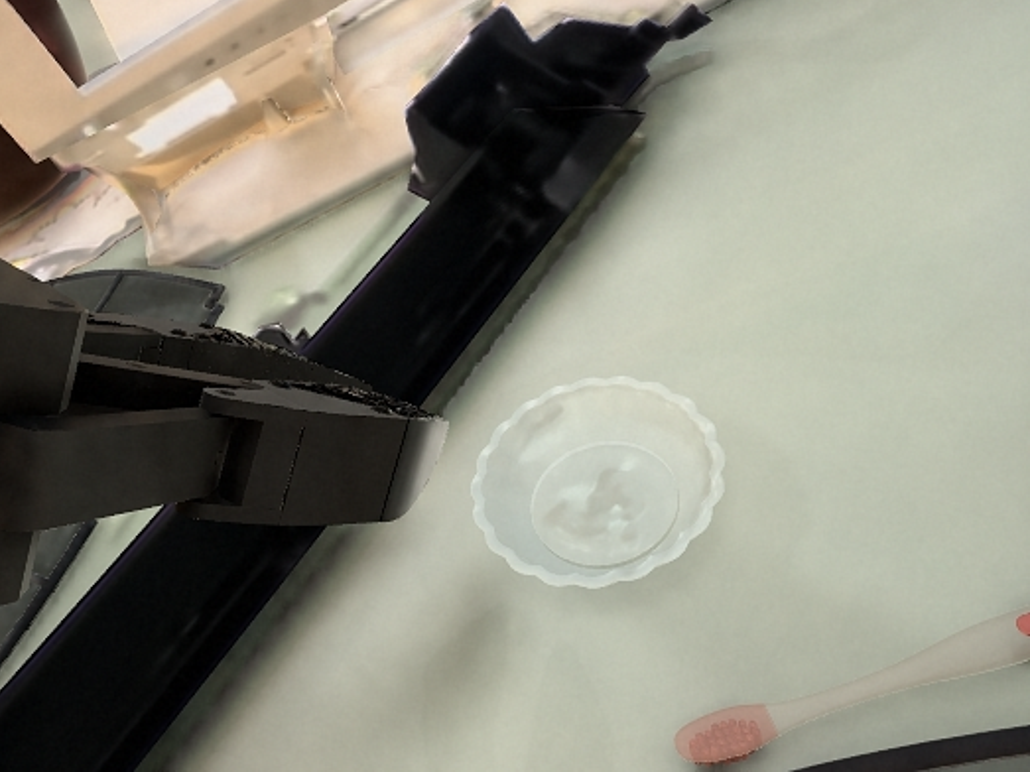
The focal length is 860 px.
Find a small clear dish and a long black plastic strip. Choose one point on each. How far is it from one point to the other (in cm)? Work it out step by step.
Small clear dish: pixel (611, 471), depth ≈ 31.1 cm
Long black plastic strip: pixel (542, 105), depth ≈ 42.2 cm
Offset across the image ≈ 16.8 cm
Depth offset = 42.2 - 31.1 = 11.1 cm
Total distance = √(offset across the image² + depth offset²) = √(16.8² + 11.1²) = 20.1 cm
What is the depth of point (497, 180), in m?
0.400
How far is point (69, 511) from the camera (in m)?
0.146
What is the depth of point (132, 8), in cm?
60.8
